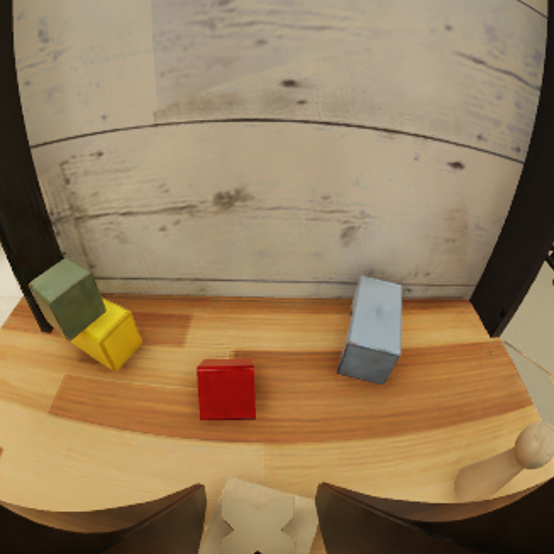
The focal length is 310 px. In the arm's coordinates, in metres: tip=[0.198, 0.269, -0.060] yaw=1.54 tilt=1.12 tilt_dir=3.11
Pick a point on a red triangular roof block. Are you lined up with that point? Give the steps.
Red triangular roof block: at (238, 402)
Spot straight below the gripper: (260, 502)
Error right in the image ≈ -0.011 m
Error up in the image ≈ 0.051 m
Image right, in the arm's axes = (cos(yaw), sin(yaw)) = (cos(1.54), sin(1.54)) = (0.031, 1.000)
Image up, in the arm's axes = (-sin(yaw), cos(yaw)) = (-1.000, 0.031)
Move = error right * image right + error up * image up = -0.011 * (0.031, 1.000) + 0.051 * (-1.000, 0.031) = (-0.051, -0.009) m
Target = tip + move = (0.198, 0.269) + (-0.051, -0.009) = (0.147, 0.260) m
Distance to move = sqrt((-0.051)^2 + (-0.009)^2) = 0.052 m
Lined up (within 0.02 m)? 0.052 >= 0.02, so no
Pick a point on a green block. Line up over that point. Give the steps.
Green block: at (72, 287)
Spot straight below the gripper: (260, 502)
Error right in the image ≈ -0.095 m
Error up in the image ≈ 0.080 m
Image right, in the arm's axes = (cos(yaw), sin(yaw)) = (cos(1.54), sin(1.54)) = (0.031, 1.000)
Image up, in the arm's axes = (-sin(yaw), cos(yaw)) = (-1.000, 0.031)
Move = error right * image right + error up * image up = -0.095 * (0.031, 1.000) + 0.080 * (-1.000, 0.031) = (-0.083, -0.093) m
Target = tip + move = (0.198, 0.269) + (-0.083, -0.093) = (0.115, 0.176) m
Distance to move = sqrt((-0.083)^2 + (-0.093)^2) = 0.125 m
Lined up to begin with (within 0.02 m)? 0.125 >= 0.02, so no
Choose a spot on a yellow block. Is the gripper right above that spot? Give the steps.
Yellow block: at (117, 327)
Spot straight below the gripper: (260, 502)
Error right in the image ≈ -0.079 m
Error up in the image ≈ 0.083 m
Image right, in the arm's axes = (cos(yaw), sin(yaw)) = (cos(1.54), sin(1.54)) = (0.031, 1.000)
Image up, in the arm's axes = (-sin(yaw), cos(yaw)) = (-1.000, 0.031)
Move = error right * image right + error up * image up = -0.079 * (0.031, 1.000) + 0.083 * (-1.000, 0.031) = (-0.085, -0.076) m
Target = tip + move = (0.198, 0.269) + (-0.085, -0.076) = (0.113, 0.193) m
Distance to move = sqrt((-0.085)^2 + (-0.076)^2) = 0.114 m
Lined up (within 0.02 m)? 0.114 >= 0.02, so no
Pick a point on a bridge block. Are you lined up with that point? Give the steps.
Bridge block: at (365, 346)
Spot straight below the gripper: (260, 502)
Error right in the image ≈ 0.054 m
Error up in the image ≈ 0.069 m
Image right, in the arm's axes = (cos(yaw), sin(yaw)) = (cos(1.54), sin(1.54)) = (0.031, 1.000)
Image up, in the arm's axes = (-sin(yaw), cos(yaw)) = (-1.000, 0.031)
Move = error right * image right + error up * image up = 0.054 * (0.031, 1.000) + 0.069 * (-1.000, 0.031) = (-0.067, 0.056) m
Target = tip + move = (0.198, 0.269) + (-0.067, 0.056) = (0.131, 0.325) m
Distance to move = sqrt((-0.067)^2 + 0.056^2) = 0.087 m
Lined up (within 0.02 m)? 0.087 >= 0.02, so no
